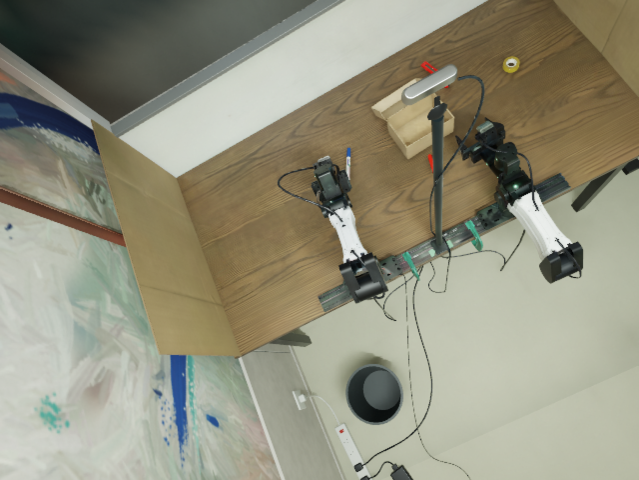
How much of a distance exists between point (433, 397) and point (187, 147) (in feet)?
5.15

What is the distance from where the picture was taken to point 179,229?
1.61 m

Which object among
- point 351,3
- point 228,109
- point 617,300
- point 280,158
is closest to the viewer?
point 351,3

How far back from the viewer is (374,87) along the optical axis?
67.08 inches

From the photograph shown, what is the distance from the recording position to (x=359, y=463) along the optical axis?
199.5 centimetres

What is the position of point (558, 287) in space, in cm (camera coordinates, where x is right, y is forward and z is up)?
(111.9, 202.0, -22.2)

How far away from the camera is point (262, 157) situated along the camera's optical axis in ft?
5.76

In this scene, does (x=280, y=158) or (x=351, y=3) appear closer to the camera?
(x=351, y=3)

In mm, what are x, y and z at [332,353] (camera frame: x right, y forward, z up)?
(69, 2212, -581)

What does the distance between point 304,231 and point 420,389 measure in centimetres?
101.9

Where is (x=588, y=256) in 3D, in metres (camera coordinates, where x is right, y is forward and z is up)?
(1.260, 2.021, -0.077)

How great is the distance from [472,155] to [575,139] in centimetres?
42.2

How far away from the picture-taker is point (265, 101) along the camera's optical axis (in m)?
1.66

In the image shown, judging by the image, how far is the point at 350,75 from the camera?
68.08 inches

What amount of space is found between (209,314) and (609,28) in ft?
5.35

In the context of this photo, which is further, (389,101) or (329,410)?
(329,410)

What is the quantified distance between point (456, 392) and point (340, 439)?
59.2 centimetres

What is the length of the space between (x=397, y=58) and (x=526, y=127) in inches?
22.22

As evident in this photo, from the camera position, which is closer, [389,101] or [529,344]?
[389,101]

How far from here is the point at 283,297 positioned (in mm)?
1576

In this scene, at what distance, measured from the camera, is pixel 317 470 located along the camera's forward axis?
1.77 m

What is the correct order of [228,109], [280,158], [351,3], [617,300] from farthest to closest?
[617,300] → [280,158] → [228,109] → [351,3]

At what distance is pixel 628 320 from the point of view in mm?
1913
